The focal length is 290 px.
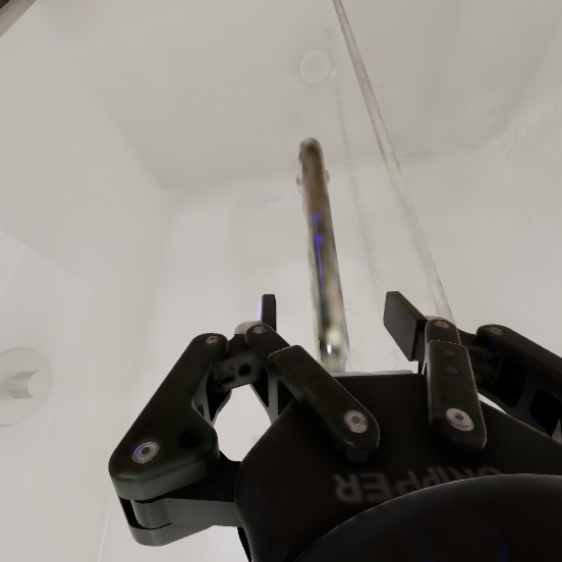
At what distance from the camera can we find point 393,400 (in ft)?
0.28

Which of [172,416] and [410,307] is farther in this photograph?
[410,307]

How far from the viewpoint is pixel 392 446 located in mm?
71

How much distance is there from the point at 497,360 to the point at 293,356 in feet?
0.28

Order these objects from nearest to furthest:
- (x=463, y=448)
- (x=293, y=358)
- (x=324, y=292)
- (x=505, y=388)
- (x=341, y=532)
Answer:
1. (x=341, y=532)
2. (x=463, y=448)
3. (x=293, y=358)
4. (x=505, y=388)
5. (x=324, y=292)

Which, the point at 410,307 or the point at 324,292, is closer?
the point at 410,307

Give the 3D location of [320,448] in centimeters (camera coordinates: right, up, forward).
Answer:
(0.9, -4.1, 7.1)

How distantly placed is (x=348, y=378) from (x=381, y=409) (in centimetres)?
1.5

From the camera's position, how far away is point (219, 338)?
0.11m

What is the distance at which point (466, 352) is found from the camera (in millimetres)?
95

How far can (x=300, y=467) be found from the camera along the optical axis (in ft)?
0.22

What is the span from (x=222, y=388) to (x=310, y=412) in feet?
0.16

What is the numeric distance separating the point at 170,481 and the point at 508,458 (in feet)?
0.26

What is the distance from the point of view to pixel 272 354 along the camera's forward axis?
0.10 meters

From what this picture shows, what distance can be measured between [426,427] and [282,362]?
43 millimetres

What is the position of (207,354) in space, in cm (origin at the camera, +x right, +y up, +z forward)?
(-2.6, -2.6, 10.3)

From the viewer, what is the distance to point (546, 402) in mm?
101

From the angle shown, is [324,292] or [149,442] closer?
[149,442]

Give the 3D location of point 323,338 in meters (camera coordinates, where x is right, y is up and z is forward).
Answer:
(0.025, -0.033, 0.170)

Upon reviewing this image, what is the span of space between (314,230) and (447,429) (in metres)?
0.15

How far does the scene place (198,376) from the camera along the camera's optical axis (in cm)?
9.3

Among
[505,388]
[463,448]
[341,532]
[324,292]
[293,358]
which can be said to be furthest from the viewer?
[324,292]

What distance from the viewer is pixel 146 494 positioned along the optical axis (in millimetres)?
66
